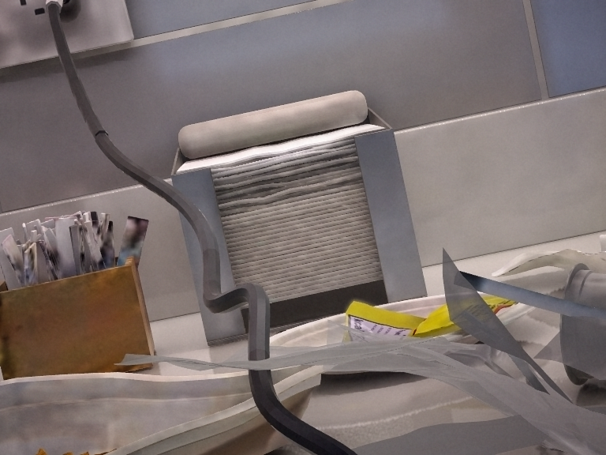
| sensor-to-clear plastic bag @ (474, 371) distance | 48 centimetres |
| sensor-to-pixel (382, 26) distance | 117 centimetres |
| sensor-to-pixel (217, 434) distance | 64 centimetres |
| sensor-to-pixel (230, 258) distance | 100 centimetres |
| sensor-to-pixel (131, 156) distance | 119 centimetres |
